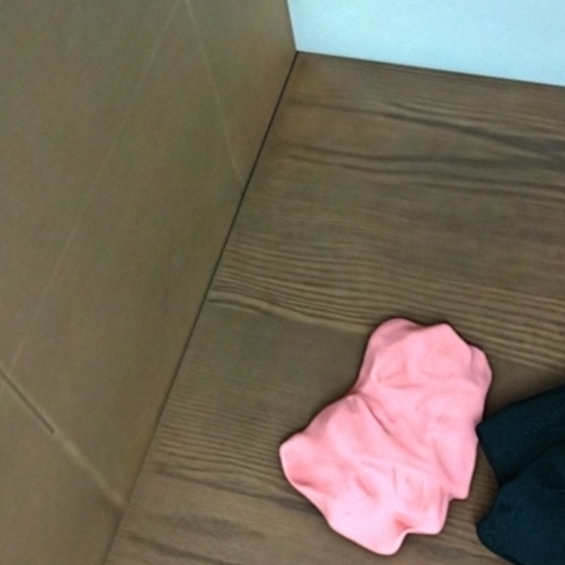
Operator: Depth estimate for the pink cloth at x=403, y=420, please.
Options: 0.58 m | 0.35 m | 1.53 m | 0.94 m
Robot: 0.94 m
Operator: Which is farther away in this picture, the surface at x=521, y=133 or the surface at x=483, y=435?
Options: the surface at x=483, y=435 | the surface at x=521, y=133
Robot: the surface at x=521, y=133
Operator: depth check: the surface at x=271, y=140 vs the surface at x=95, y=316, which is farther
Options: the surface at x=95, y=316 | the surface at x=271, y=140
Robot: the surface at x=271, y=140
